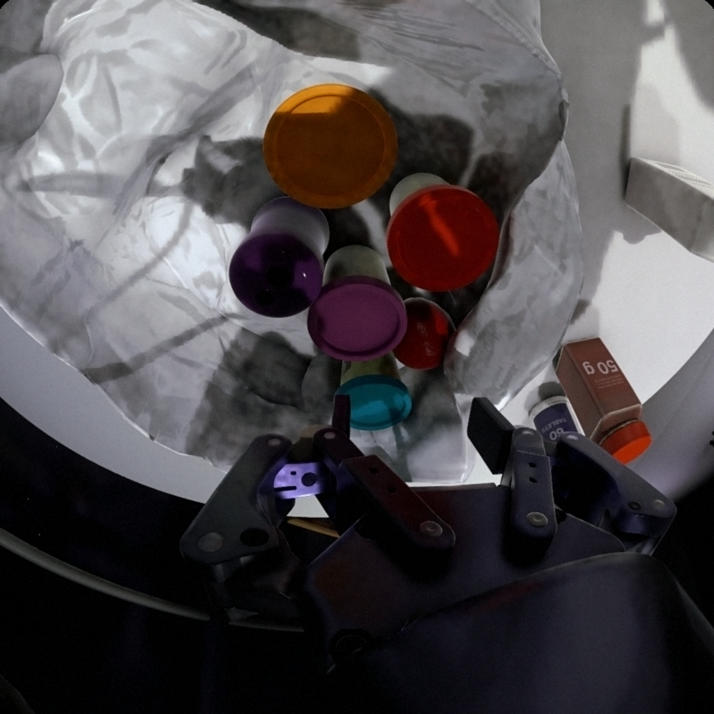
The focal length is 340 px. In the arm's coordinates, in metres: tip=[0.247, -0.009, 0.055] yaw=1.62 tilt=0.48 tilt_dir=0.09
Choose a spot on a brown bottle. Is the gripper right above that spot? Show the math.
Brown bottle: at (606, 404)
Going straight down, the gripper lands at: (397, 341)
Gap right in the picture ≈ 0.162 m
Gap up in the picture ≈ -0.027 m
Picture right, in the arm's axes = (cos(yaw), sin(yaw)) = (cos(1.62), sin(1.62)) = (-0.049, 0.999)
Picture up, in the arm's axes = (-sin(yaw), cos(yaw)) = (-0.999, -0.049)
Move = gap right × picture right + gap up × picture up = 0.162 × (-0.049, 0.999) + (-0.027) × (-0.999, -0.049) = (0.019, 0.163) m
Goal = tip + move = (0.247, -0.009) + (0.019, 0.163) = (0.266, 0.154) m
Length of the move = √(0.019² + 0.163²) = 0.164 m
Lined up (within 0.02 m)? 0.164 ≥ 0.02, so no
